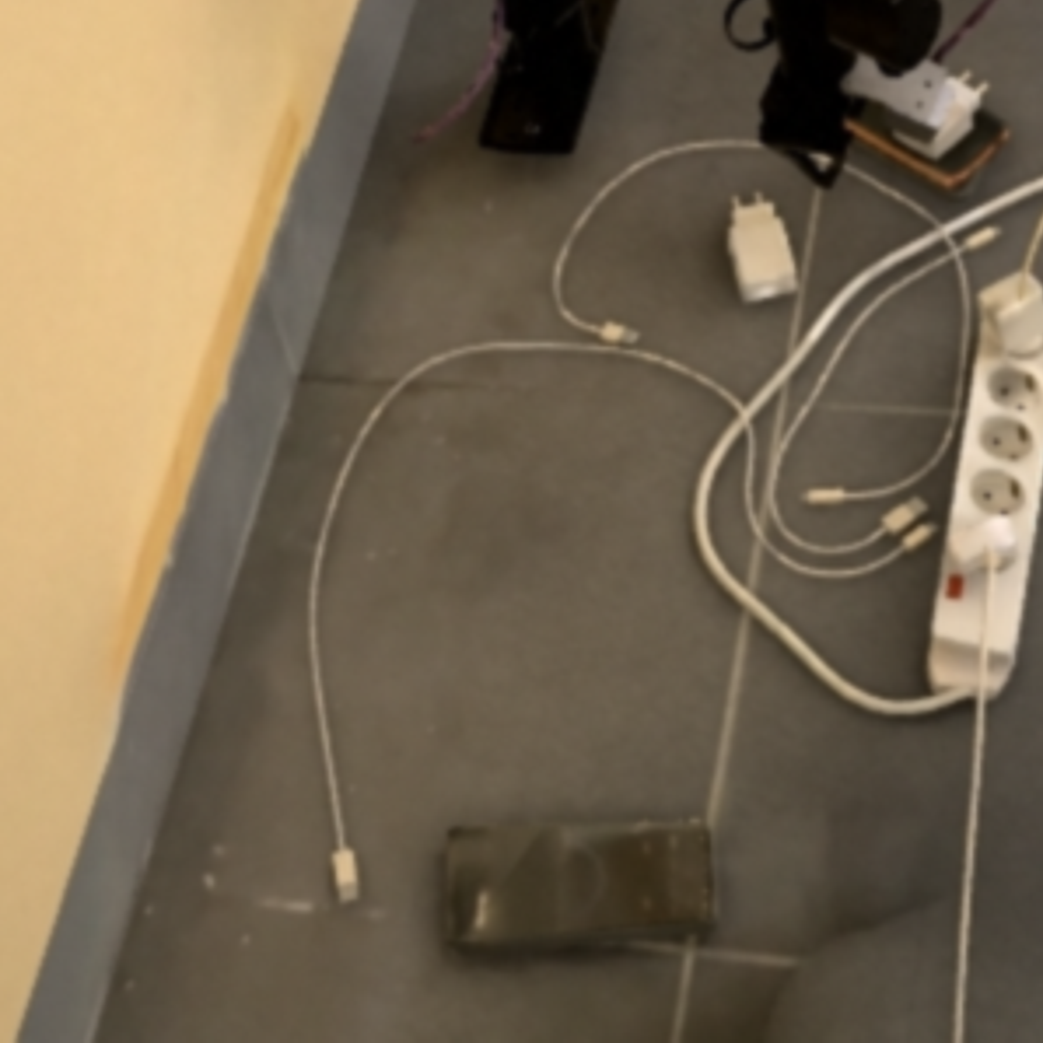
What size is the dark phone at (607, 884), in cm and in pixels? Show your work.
True size ≈ 17.7 cm
Opposite edges: (448, 891), (716, 880)
Apparent size = sqrt((716 - 448)^2 + (891 - 880)^2) = 268 px
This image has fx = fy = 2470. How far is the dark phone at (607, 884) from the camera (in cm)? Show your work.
Distance = focal length * true size / apparent size = 2470 * 17.7 / 268 = 163.1 cm
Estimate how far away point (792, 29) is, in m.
1.753
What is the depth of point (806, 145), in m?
1.808
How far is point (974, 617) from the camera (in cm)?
166.4
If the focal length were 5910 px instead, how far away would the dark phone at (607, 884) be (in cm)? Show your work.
Distance = focal length * true size / apparent size = 5910 * 17.7 / 268 = 390.3 cm
